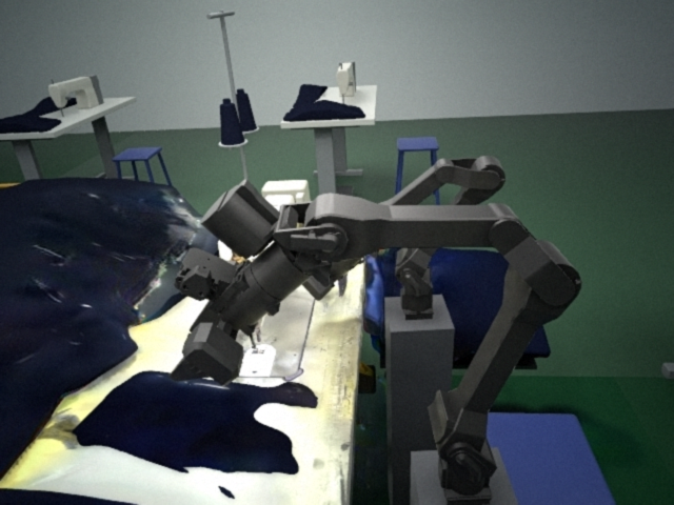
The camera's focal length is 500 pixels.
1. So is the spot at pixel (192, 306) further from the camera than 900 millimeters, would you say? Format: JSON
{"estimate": true}
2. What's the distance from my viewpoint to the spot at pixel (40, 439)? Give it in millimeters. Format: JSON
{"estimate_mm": 873}
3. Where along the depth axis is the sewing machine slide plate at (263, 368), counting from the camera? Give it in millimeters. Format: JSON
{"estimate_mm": 1003}
